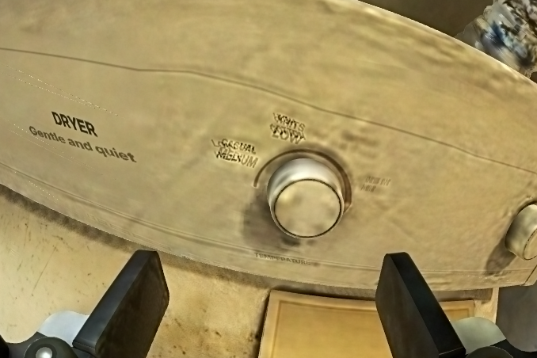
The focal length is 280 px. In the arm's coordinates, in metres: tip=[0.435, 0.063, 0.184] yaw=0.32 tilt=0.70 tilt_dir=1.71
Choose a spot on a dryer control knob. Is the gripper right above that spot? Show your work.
Dryer control knob: at (318, 196)
Where the gripper would land: (255, 266)
Error right in the image: about 0.024 m
Error up in the image: about 0.032 m
Image right, in the arm's axes = (cos(yaw), sin(yaw)) = (cos(0.32), sin(0.32)) = (0.949, 0.315)
Image up, in the arm's axes = (-sin(yaw), cos(yaw)) = (-0.315, 0.949)
Move = error right * image right + error up * image up = 0.024 * (0.949, 0.315) + 0.032 * (-0.315, 0.949) = (0.013, 0.038) m
Goal = tip + move = (0.435, 0.063) + (0.013, 0.038) = (0.448, 0.101) m
Length of the move = sqrt(0.013^2 + 0.038^2) = 0.040 m
Lined up (within 0.02 m)? 0.040 >= 0.02, so no
